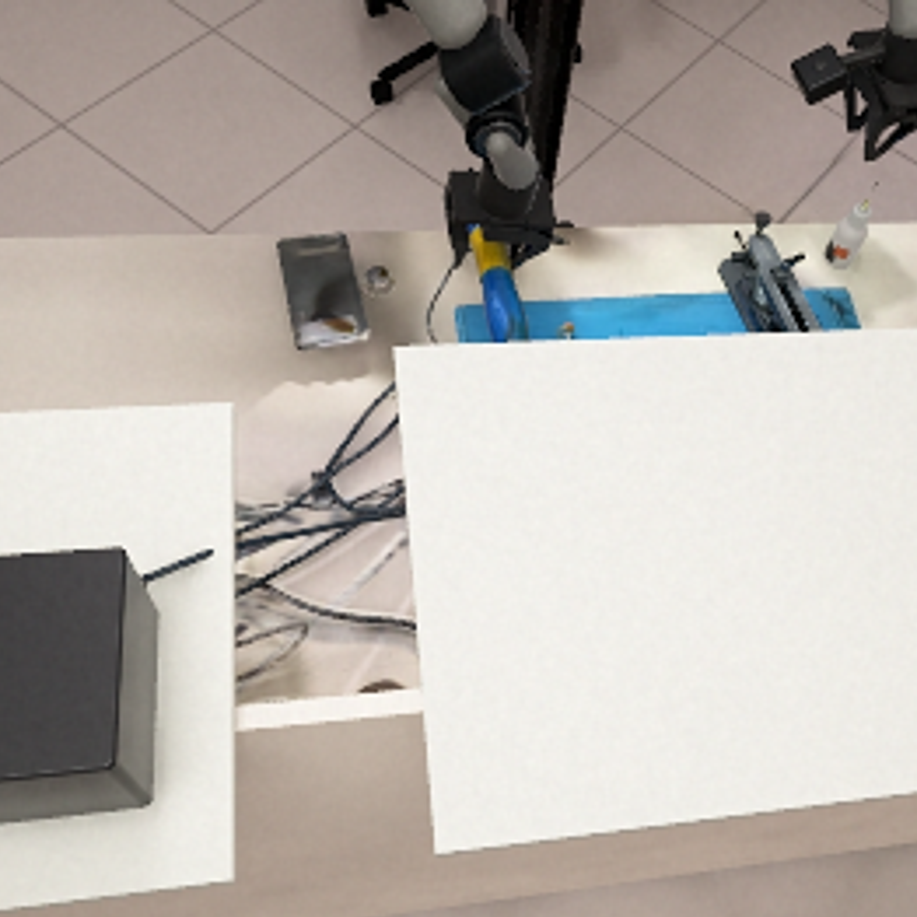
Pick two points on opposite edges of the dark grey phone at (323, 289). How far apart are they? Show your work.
Real size: about 7.2 cm
Endpoints: (287, 297), (356, 283)
Size in the image = sqrt((356 - 287)^2 + (297 - 283)^2) = 70 px
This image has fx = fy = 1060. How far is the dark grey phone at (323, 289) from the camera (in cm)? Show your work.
Distance = focal length * real size / size in the image = 1060 * 7.2 / 70 = 109.0 cm
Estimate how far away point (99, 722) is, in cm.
56.2
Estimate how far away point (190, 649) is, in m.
0.684
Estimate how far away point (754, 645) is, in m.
0.743
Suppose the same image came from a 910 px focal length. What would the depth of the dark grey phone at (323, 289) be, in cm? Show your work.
Distance = focal length * real size / size in the image = 910 * 7.2 / 70 = 93.6 cm
